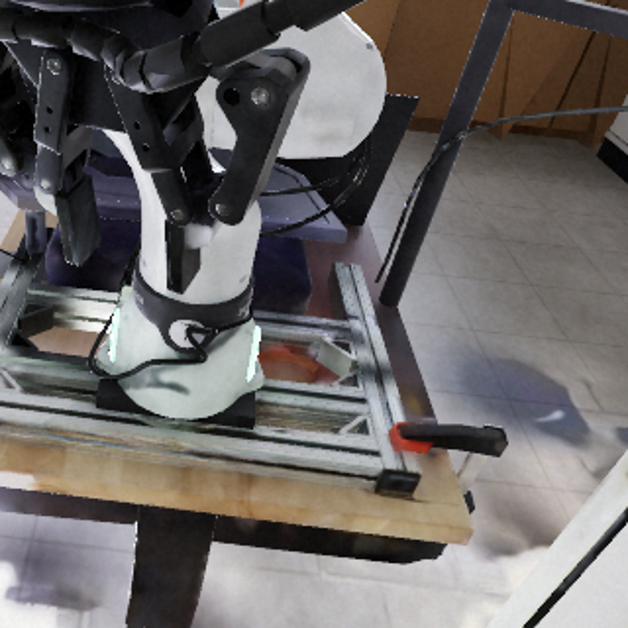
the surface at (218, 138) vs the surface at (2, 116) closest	The surface at (2, 116).
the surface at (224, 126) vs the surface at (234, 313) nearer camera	The surface at (224, 126).
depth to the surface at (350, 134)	517 millimeters.
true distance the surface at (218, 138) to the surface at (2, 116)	279 millimeters.
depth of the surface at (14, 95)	245 millimeters.
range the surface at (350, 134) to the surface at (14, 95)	312 millimeters.
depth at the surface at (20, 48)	213 millimeters.
